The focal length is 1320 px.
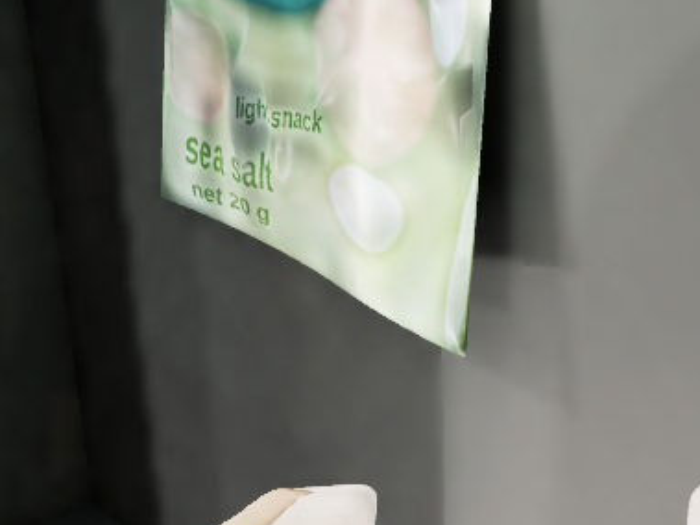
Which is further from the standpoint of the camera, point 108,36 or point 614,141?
point 108,36

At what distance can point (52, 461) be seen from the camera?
63.7 cm

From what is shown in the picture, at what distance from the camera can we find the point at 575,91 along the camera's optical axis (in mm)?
337

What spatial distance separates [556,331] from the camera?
36.8cm

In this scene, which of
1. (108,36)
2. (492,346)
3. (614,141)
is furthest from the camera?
(108,36)

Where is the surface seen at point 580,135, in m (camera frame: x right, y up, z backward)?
(0.060, 0.033, -0.340)

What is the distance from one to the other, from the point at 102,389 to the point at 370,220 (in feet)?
0.93

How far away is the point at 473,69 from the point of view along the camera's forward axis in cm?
34.4

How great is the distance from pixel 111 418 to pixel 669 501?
0.33m

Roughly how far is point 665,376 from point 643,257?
3.2 cm

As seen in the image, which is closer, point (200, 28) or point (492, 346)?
point (492, 346)

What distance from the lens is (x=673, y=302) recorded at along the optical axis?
0.33m

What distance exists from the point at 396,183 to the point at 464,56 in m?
0.04

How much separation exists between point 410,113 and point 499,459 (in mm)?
117

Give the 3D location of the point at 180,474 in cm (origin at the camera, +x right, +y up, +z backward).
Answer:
(-7.3, -9.1, -57.7)

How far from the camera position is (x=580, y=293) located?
35.6cm

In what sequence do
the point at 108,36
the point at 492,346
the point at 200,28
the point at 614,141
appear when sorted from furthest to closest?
the point at 108,36
the point at 200,28
the point at 492,346
the point at 614,141

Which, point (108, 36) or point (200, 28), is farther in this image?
point (108, 36)

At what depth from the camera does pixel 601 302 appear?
1.152ft

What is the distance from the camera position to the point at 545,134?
0.35m

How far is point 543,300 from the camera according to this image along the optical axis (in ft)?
1.21

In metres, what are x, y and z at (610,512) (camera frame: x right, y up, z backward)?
(0.074, -0.071, -0.372)

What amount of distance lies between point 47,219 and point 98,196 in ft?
0.16
